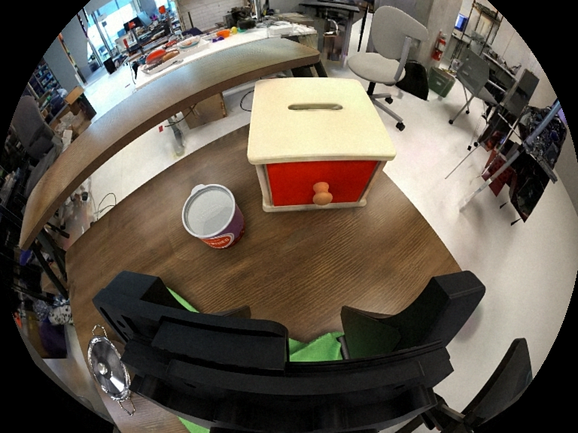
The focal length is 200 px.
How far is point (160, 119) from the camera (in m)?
0.195
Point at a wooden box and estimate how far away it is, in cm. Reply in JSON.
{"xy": [350, 149], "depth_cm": 17.4}
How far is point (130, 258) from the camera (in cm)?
24.3
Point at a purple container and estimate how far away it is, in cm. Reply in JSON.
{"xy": [226, 243], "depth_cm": 23.3}
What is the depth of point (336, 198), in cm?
25.6
